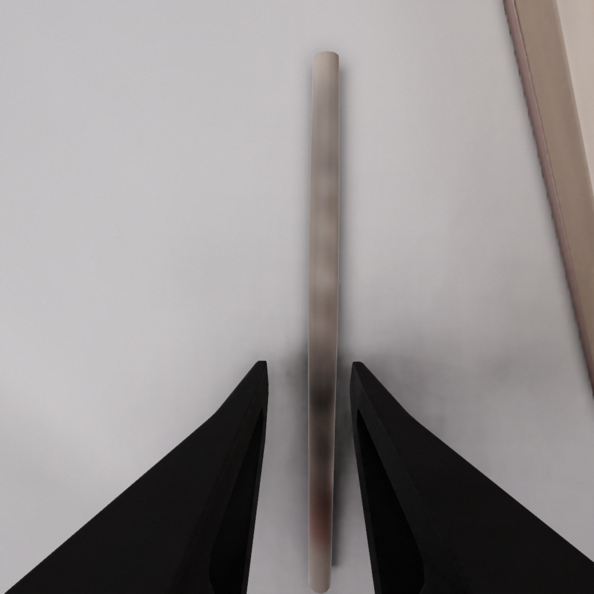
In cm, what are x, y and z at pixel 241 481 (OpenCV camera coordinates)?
(-1.5, 5.0, 8.7)

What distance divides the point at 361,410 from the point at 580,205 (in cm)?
9.7

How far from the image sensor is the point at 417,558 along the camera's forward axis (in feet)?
0.252

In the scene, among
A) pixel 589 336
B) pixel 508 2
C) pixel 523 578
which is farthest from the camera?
pixel 589 336

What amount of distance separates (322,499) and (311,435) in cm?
2.7

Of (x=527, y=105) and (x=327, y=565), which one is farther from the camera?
(x=327, y=565)

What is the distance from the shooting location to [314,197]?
103mm

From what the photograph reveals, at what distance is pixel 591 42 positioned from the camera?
89 mm

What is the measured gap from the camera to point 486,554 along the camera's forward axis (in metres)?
0.040

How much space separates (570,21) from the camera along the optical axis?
8.7 cm

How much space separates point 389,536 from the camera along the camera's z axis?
0.079 m

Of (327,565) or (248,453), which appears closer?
(248,453)

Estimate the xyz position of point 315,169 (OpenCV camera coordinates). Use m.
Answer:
(0.006, -0.040, 0.101)

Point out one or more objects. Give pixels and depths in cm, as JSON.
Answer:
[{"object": "wooden stick", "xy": [324, 409], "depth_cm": 11.7}]

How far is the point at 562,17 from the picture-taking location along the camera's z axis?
0.287ft

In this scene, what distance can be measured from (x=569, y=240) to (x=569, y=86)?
0.049m

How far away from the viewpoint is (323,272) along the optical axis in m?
0.106
